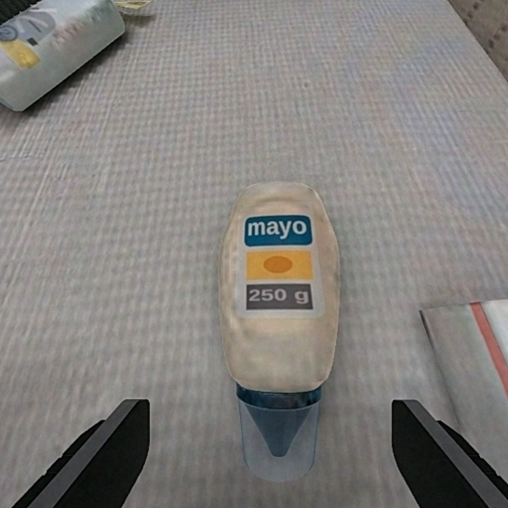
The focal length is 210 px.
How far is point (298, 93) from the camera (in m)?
0.235
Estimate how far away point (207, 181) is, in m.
0.192
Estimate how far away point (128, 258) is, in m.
0.166
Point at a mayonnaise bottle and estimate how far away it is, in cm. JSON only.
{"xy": [260, 351], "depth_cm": 10.3}
